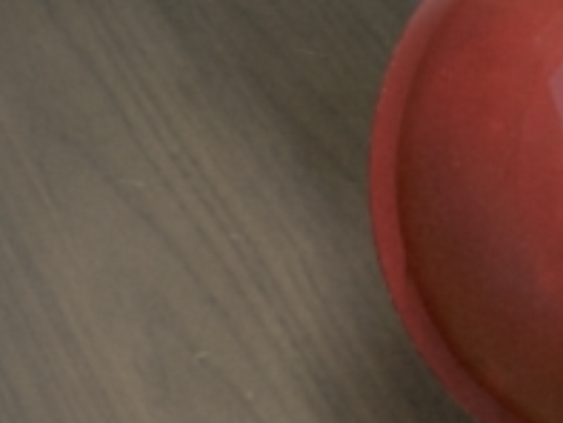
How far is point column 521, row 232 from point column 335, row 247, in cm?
My estimate is 14.5cm.
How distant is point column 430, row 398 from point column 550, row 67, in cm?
12.6cm or so.
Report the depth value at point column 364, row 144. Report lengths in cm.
Maybe 71.5cm.
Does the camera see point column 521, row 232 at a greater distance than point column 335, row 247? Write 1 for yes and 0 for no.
0
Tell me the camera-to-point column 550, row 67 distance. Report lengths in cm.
Maybe 53.9cm.
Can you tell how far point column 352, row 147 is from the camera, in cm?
Its depth is about 71.4cm.
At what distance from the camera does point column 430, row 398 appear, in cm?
62.5cm or so.
